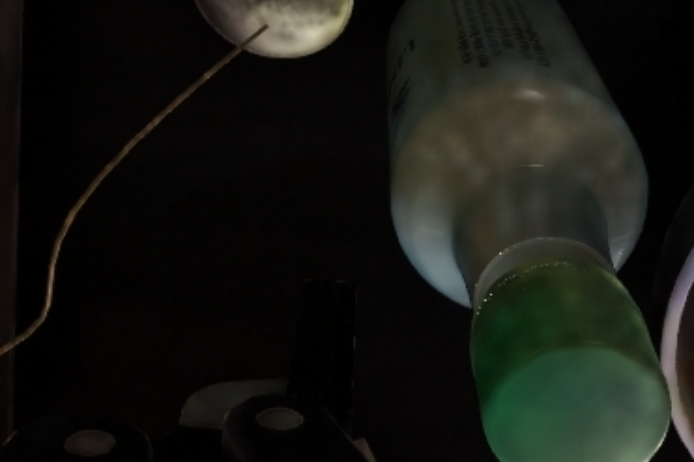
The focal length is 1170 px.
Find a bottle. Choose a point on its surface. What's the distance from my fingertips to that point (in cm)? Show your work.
Where the fingertips would meet: pixel (552, 339), depth ≈ 17.0 cm
Bottle: pixel (513, 176), depth ≈ 19.8 cm
Ahead = object depth - fingertip depth = 19.8 - 17.0 = 2.8 cm
Right of the fingertips ≈ -0.1 cm
Down from the fingertips ≈ -2.3 cm
Straight-line distance = √(ahead² + right² + down²) = √(2.8² + (-0.1)² + (-2.3)²) = 3.6 cm
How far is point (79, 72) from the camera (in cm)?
31.4
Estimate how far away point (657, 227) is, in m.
0.326
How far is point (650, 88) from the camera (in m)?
0.311
